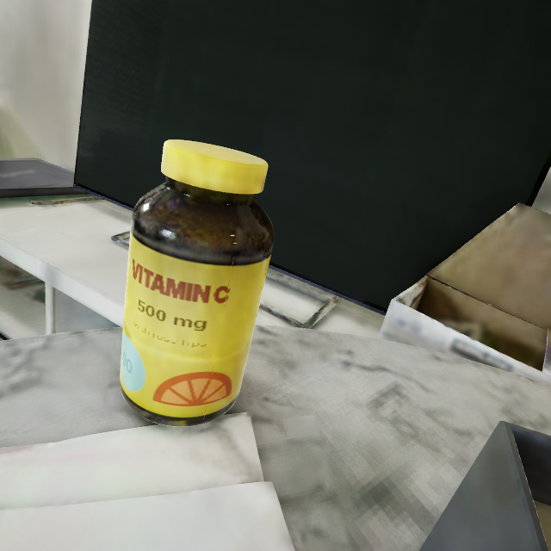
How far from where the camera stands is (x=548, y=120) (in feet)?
1.721

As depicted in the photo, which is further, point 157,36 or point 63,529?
point 157,36

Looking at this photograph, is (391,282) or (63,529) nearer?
(63,529)

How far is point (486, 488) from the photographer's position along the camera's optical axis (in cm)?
10.7

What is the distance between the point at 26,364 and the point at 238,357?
14.6 cm

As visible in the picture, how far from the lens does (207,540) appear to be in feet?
0.577

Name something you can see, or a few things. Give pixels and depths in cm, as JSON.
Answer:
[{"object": "yellow jar", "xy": [191, 296], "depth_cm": 19.6}]

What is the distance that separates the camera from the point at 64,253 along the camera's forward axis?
713 millimetres

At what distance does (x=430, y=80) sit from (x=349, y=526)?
600 millimetres

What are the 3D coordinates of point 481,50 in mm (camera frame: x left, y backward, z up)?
(-292, -544, 318)

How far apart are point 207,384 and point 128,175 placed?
30.27 inches

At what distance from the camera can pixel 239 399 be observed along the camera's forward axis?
0.270m

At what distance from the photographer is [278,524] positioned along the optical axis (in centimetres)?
18.9

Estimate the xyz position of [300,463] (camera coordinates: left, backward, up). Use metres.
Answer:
(-0.015, -0.232, -0.113)

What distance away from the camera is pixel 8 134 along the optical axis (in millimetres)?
1397

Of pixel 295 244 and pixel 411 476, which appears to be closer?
pixel 411 476

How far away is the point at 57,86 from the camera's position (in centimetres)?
123.0

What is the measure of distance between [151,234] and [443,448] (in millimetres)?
242
